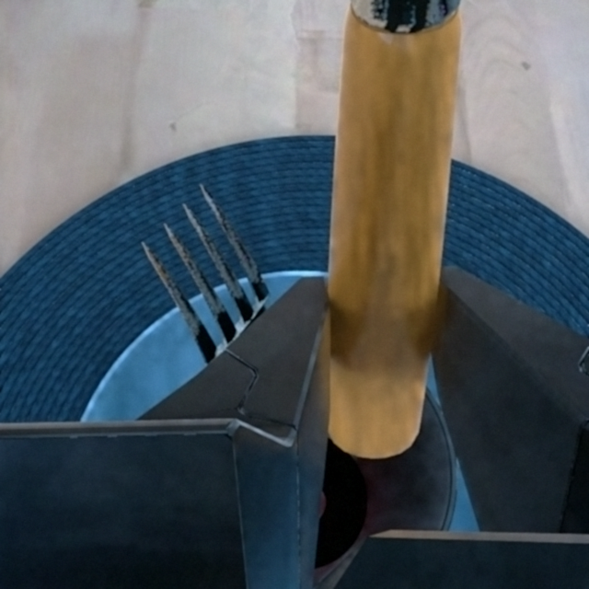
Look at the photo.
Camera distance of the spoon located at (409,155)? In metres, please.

0.072

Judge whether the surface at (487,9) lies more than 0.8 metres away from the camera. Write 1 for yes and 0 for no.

0

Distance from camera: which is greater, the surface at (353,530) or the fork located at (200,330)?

surface at (353,530)

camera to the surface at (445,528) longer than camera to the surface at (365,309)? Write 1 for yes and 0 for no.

1

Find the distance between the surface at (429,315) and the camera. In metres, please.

0.098

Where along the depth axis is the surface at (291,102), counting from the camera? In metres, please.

0.387

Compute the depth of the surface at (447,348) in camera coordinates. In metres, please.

0.097

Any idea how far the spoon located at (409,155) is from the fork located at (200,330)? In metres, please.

0.101

